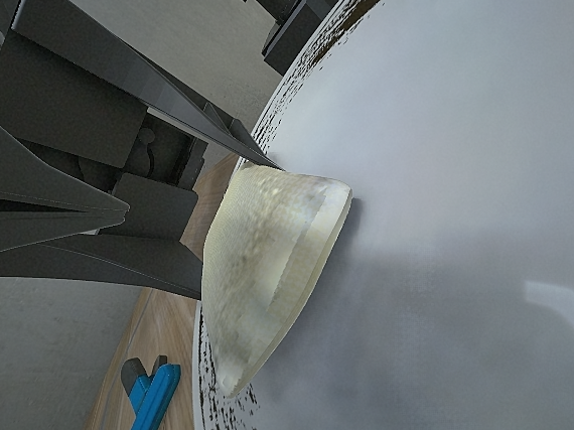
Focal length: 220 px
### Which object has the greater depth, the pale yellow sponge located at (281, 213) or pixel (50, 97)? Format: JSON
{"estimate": "pixel (50, 97)"}

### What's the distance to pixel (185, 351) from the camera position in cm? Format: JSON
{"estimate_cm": 19.7}

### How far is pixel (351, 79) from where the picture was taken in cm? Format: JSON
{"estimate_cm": 12.4}

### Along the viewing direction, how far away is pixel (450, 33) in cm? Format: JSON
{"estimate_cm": 7.7}

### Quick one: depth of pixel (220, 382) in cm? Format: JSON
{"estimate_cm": 7.8}

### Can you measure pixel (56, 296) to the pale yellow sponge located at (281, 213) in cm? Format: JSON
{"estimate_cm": 81.2}

